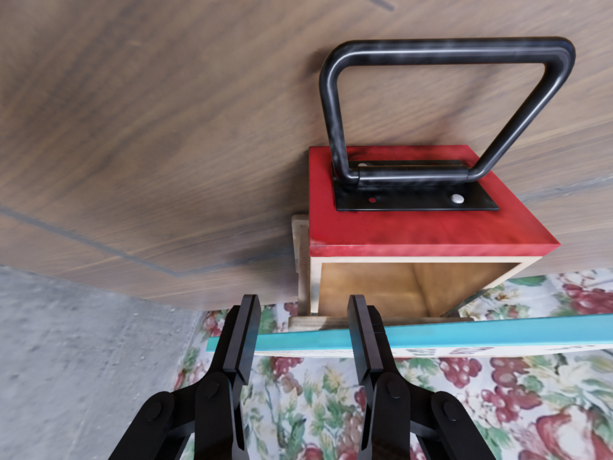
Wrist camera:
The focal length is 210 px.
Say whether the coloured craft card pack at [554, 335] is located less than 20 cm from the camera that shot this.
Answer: Yes
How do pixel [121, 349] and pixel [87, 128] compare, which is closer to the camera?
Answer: Pixel [87, 128]
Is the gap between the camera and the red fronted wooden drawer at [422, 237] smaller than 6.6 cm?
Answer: No
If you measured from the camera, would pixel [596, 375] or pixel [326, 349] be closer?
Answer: Pixel [326, 349]
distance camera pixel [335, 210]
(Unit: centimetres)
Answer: 11.0 cm
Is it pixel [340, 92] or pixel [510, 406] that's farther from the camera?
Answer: Pixel [510, 406]
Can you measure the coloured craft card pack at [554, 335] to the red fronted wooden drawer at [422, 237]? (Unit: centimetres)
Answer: 8.6 cm
